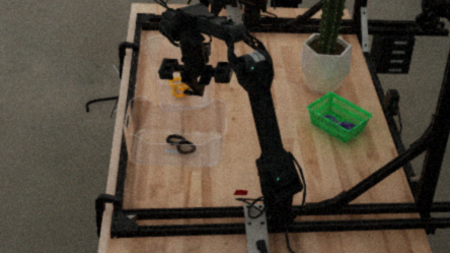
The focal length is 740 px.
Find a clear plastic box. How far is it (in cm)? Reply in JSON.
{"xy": [205, 132], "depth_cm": 202.6}
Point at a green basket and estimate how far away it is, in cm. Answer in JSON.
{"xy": [314, 115], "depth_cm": 207.9}
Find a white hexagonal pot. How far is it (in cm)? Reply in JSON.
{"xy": [326, 77], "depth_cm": 217.2}
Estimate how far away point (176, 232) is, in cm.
169.7
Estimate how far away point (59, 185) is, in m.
3.010
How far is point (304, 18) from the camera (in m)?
2.505
